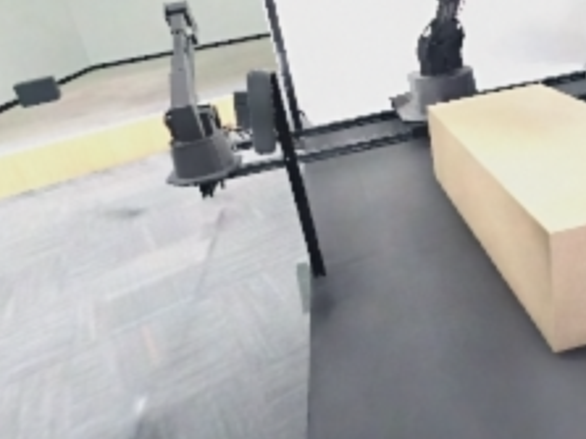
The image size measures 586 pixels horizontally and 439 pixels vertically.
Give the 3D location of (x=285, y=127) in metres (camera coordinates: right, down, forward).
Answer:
(-0.003, -0.101, 0.536)

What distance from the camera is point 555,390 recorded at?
1.248 feet

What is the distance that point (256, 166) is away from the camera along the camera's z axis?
3.261 feet

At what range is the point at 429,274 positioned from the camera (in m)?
0.561

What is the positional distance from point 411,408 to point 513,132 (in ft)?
1.108

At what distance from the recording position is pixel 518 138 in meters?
0.533

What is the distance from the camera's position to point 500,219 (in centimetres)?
47.7

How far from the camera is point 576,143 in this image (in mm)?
483

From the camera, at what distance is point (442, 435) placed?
38.0 cm

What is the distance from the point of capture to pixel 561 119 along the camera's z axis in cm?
55.1

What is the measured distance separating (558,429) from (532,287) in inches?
4.87

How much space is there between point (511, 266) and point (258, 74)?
1.054ft

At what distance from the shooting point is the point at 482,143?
545 mm

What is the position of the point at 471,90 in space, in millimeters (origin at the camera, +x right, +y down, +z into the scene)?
(360, -258, 921)

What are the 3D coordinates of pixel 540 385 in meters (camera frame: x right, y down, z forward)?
(0.206, 0.136, 0.389)
